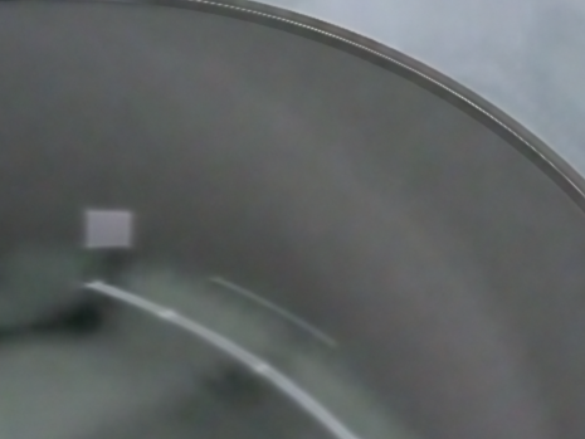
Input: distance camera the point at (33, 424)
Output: 11.8 inches
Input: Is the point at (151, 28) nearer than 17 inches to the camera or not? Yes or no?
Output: Yes
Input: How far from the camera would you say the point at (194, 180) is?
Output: 11.6 inches
